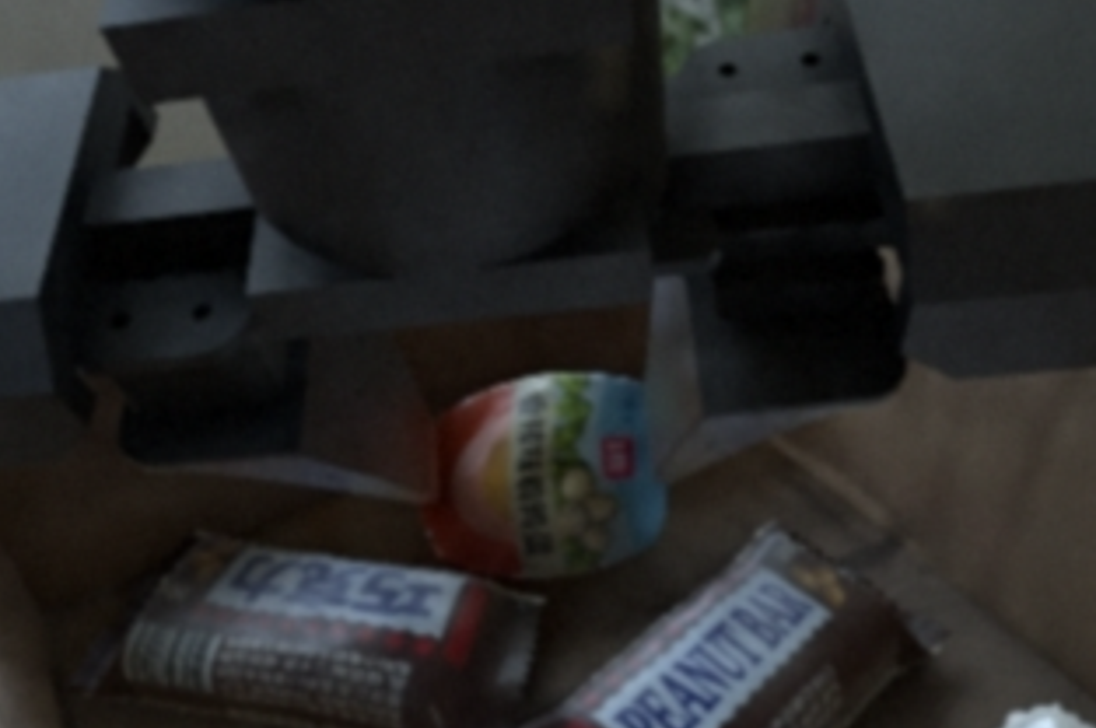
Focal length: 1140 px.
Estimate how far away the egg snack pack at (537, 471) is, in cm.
22.7
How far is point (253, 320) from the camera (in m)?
0.16
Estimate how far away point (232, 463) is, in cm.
16.8
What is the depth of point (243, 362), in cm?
16.1
